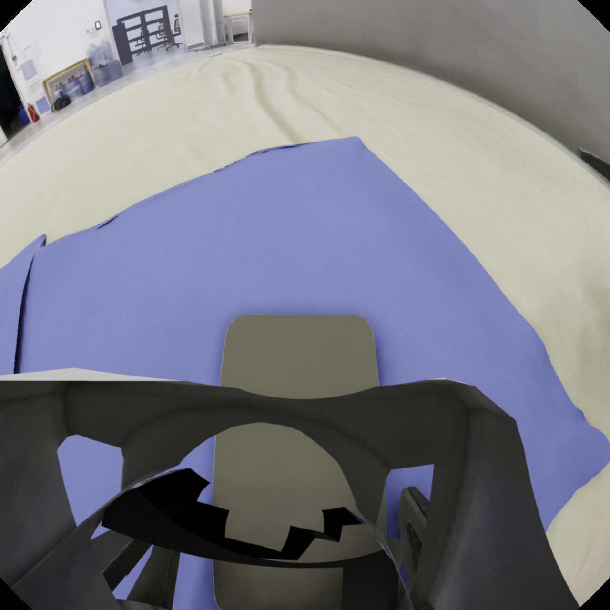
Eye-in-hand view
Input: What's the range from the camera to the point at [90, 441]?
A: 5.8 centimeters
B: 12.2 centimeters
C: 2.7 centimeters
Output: B
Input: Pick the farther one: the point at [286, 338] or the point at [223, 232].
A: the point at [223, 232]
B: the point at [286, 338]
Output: A
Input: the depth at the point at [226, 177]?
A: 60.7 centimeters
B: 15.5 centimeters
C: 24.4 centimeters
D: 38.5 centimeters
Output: C
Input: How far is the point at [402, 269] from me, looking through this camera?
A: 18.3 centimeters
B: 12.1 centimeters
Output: A
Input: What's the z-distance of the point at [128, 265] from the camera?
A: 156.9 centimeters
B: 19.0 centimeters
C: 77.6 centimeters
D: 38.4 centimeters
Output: B
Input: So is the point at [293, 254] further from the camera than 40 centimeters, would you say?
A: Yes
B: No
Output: B
